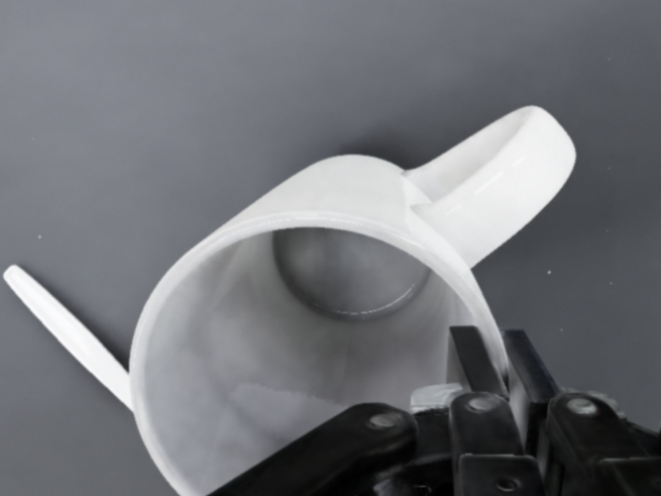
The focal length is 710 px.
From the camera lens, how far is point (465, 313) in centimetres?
19.7

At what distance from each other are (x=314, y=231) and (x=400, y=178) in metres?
0.06

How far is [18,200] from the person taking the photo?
11.82 inches

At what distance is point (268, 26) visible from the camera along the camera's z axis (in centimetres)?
27.0

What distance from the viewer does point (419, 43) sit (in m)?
0.27

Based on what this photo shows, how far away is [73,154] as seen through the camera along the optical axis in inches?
11.49

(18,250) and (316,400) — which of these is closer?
(316,400)

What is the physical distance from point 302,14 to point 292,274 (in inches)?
3.93

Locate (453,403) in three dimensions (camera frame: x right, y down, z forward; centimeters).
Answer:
(2.2, 2.8, 12.8)

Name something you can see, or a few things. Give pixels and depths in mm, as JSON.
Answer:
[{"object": "white utensil", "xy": [43, 304], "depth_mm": 310}]

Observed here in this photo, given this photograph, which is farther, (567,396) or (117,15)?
(117,15)

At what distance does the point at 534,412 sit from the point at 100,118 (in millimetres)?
218

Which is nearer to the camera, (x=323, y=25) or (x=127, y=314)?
(x=323, y=25)

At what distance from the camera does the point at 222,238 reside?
0.15m

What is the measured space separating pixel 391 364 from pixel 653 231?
125 millimetres

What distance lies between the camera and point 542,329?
29.9cm

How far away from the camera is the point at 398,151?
280 mm

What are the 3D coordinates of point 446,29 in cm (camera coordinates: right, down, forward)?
(4.4, -8.2, 26.5)
